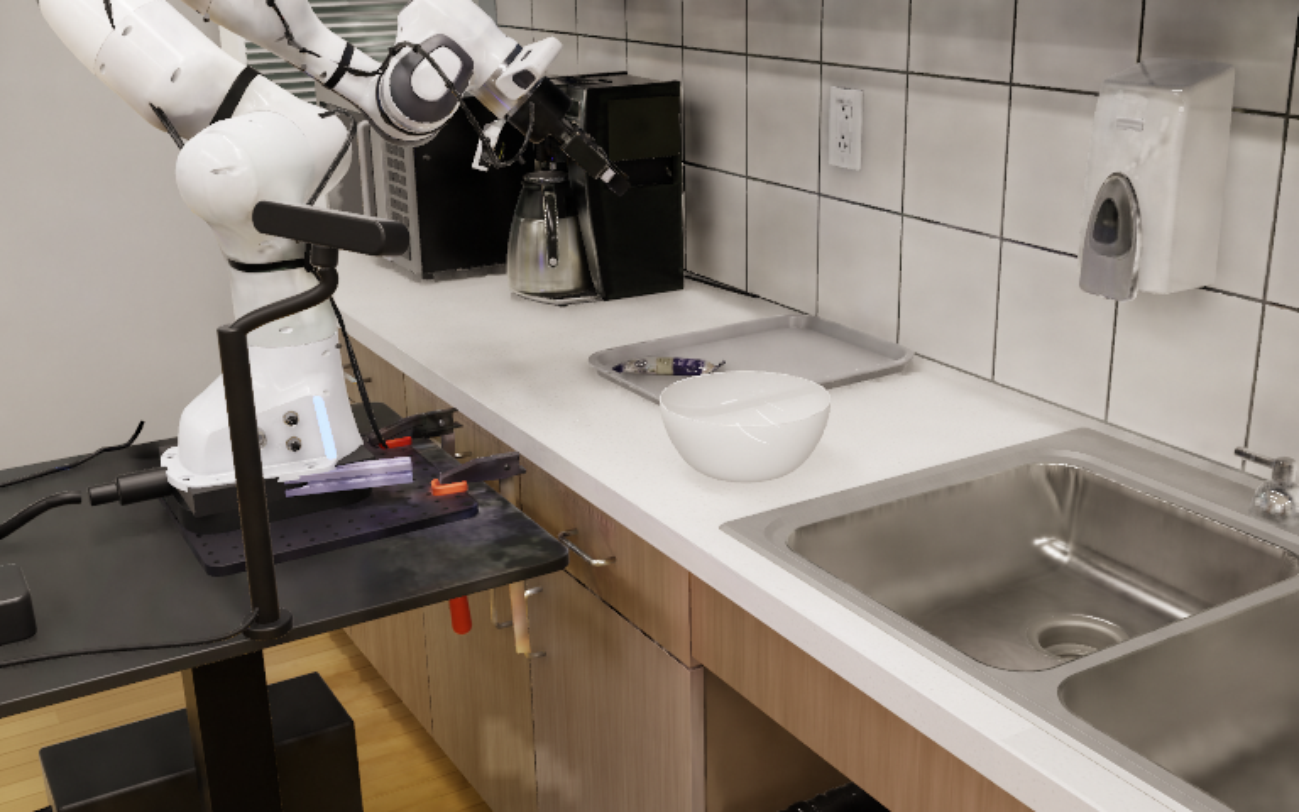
Question: In the actual world, the translucent bowl at pixel (724, 438) is how far from the low door at pixel (398, 641)? Answer in a sentence.
Answer: Taking depth into account, the translucent bowl at pixel (724, 438) and the low door at pixel (398, 641) are 1.22 m apart.

Question: Of the grey dispenser panel at pixel (1101, 266) and the low door at pixel (398, 641), which lies nearer to the camera? Answer in a sentence.
Answer: Of the grey dispenser panel at pixel (1101, 266) and the low door at pixel (398, 641), the shallower in depth is the grey dispenser panel.

Question: Whats the length of the grey dispenser panel at pixel (1101, 266)
Answer in a sentence.
Answer: The physical length of the grey dispenser panel at pixel (1101, 266) comes to roughly 0.14 m.

Question: Please tell me the depth of the steel coffee carafe at pixel (550, 246) as seen from the camera. Answer in a sentence.
Answer: The distance from the camera to the steel coffee carafe at pixel (550, 246) is 2.30 m.

